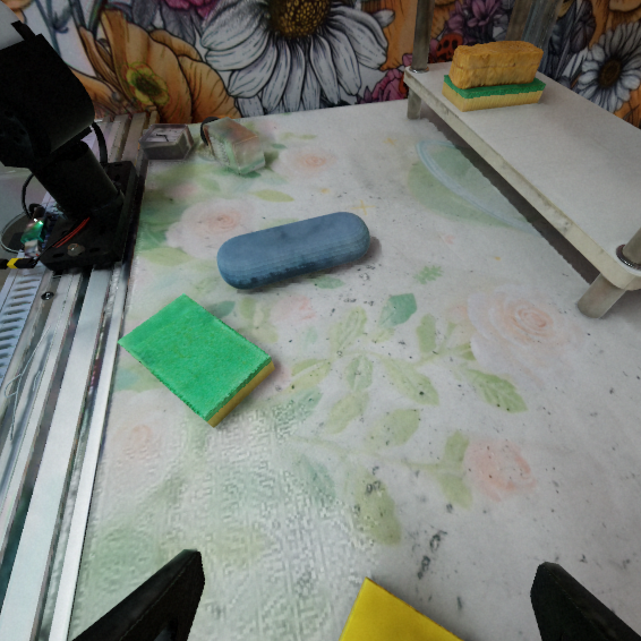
Measured from the fingertips, the blue-grey glasses case at pixel (315,244) is 11.3 inches away.
The fingertips would draw level with the green yellow cleaning sponge at pixel (182,353) after a forward move of 7.1 inches.
In the wrist camera view, aligning the jaws with the surface at (622,253) takes a move of 8.1 inches to the right and 2.9 inches up.
The approach-axis offset between the TCP and the surface at (220,561) is 3.2 inches.
In the gripper's forward direction, the gap from the tips to the surface at (622,253) measures 8.5 inches.
